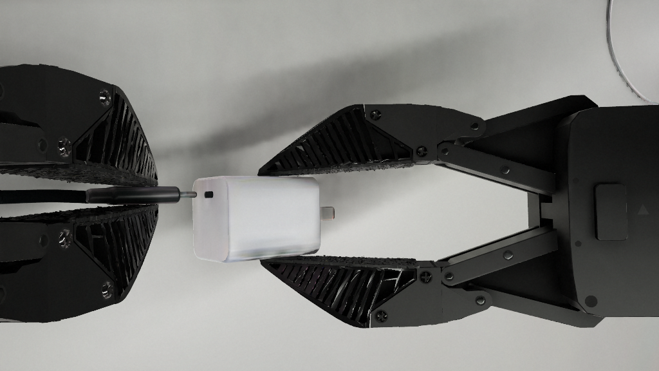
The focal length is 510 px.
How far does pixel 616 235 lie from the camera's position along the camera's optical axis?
0.19m

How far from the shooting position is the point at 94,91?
14.1 cm

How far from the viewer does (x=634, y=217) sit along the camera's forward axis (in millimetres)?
192

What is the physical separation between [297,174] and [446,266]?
0.08 meters

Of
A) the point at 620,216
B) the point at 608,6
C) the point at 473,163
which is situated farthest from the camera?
the point at 608,6

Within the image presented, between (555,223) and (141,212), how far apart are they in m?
0.16

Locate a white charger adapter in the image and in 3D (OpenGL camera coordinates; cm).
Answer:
(255, 225), at (-3.0, -1.6, -20.8)

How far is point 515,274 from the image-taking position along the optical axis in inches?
8.54

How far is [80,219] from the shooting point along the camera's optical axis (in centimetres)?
13.3

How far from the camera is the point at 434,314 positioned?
211 millimetres

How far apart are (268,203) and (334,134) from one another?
0.132ft

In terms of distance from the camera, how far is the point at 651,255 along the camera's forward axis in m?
0.19

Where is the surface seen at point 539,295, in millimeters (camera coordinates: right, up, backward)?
(88, -46, -216)

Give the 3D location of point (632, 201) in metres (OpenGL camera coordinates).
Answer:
(0.113, -0.006, -0.192)

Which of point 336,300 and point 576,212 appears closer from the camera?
point 576,212

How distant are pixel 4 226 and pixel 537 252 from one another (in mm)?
183

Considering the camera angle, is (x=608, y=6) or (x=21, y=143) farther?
(x=608, y=6)

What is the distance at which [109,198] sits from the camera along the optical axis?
0.18 meters
